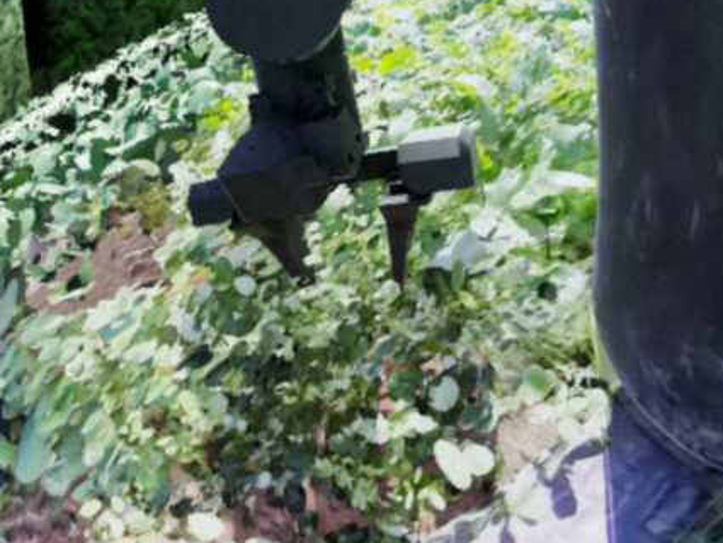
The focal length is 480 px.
Prompt: How far from the small leafy weed located at (324, 353) is the spot at (429, 271) in metres?
Response: 0.087m

Prompt: Distance between the leafy plant located at (109, 317) and the spot at (310, 2) please
In metres, please.
Response: 0.258m

Prompt: Based on this photo, what's the distance between the spot at (604, 38) and the spot at (608, 344) in metres?
Response: 0.189m

Prompt: Tell me if the leafy plant located at (109, 317) is farther away than the spot at (654, 361).
Response: yes

Prompt: So how far away from us is the spot at (310, 2) in this picture in metres?
Response: 0.169m

